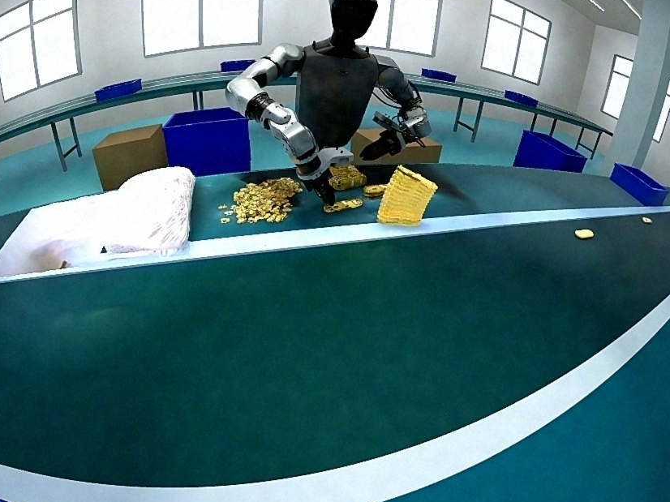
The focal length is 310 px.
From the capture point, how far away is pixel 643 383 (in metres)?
0.345

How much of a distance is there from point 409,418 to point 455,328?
17.6cm

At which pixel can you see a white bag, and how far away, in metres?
[31,248], 0.485 metres

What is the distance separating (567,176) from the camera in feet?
3.769

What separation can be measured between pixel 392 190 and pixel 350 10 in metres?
0.446

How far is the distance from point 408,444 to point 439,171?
835 millimetres

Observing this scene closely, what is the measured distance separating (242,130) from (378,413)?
78.21 inches

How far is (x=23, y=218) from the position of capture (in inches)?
24.18

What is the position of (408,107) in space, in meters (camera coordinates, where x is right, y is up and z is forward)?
(0.221, 0.431, 0.855)

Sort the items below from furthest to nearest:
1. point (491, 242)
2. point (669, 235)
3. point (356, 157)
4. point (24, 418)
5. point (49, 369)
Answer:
1. point (356, 157)
2. point (669, 235)
3. point (491, 242)
4. point (49, 369)
5. point (24, 418)

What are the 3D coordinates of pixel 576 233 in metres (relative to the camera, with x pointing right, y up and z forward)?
(0.712, 0.052, 0.732)

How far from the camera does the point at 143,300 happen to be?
45.8cm

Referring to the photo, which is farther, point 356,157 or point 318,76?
point 356,157

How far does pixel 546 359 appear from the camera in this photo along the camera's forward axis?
413 millimetres

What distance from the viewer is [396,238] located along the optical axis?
0.647 meters

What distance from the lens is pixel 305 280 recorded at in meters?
0.531

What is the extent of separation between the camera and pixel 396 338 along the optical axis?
1.463 ft
